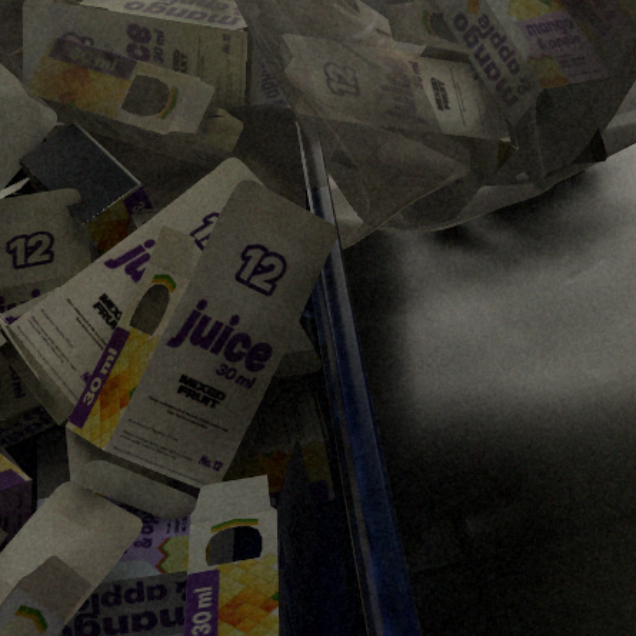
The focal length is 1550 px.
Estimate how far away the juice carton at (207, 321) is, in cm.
75.3
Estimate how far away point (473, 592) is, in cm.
78.0
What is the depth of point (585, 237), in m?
1.09
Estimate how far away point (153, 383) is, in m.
0.75
